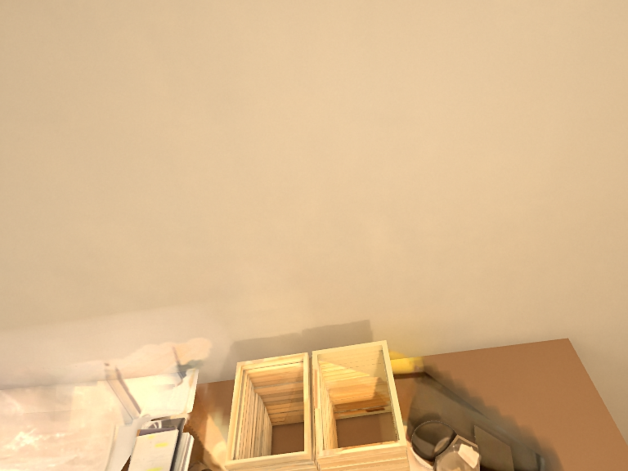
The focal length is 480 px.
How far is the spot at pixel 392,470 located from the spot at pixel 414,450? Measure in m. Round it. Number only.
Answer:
0.3
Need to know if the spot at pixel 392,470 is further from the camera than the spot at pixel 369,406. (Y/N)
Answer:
N
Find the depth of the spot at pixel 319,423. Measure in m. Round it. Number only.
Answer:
1.3
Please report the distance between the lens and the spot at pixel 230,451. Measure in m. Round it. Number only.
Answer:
1.3
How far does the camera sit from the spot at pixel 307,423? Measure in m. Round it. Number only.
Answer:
1.3
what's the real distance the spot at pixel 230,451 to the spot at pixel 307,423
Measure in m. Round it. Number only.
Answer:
0.2
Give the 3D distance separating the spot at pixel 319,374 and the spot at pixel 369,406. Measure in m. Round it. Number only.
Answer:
0.3
